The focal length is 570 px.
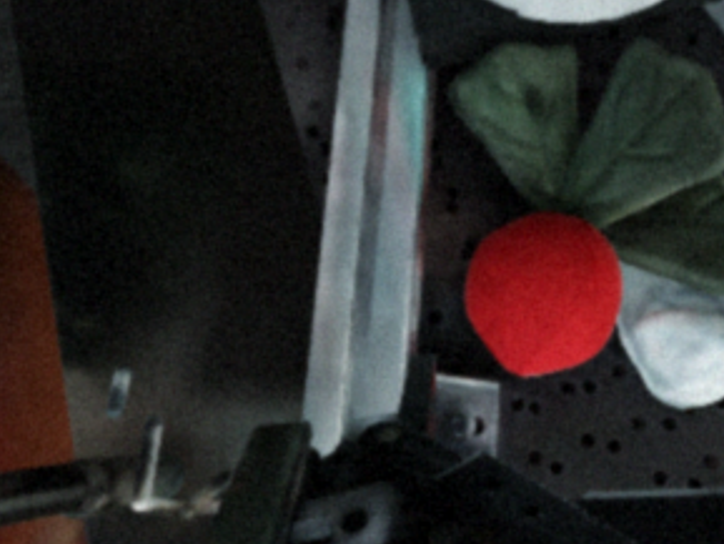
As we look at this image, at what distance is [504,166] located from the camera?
0.25 m

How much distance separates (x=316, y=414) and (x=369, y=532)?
122mm

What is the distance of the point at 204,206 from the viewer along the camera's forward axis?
325 mm

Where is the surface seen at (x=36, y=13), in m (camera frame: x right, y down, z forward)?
(-0.175, -0.143, 0.381)

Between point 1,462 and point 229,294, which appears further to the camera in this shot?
point 1,462

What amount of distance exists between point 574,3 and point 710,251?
119mm

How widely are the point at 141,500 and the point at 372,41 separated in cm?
21.2

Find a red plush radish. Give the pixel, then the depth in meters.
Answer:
(667, 226), 0.231 meters

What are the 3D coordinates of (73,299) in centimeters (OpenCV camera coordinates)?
(-13.8, 1.6, 32.4)

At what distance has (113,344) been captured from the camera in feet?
1.03

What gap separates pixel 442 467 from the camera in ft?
0.32

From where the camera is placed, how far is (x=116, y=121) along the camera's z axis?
13.80 inches

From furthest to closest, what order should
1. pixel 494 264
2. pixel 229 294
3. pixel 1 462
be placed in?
1. pixel 1 462
2. pixel 229 294
3. pixel 494 264

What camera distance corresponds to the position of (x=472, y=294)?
0.23 m

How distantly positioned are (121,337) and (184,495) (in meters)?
0.09

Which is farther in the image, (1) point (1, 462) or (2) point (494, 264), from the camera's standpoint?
(1) point (1, 462)

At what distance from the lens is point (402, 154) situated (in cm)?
25.3

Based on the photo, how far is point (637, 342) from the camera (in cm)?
23.5
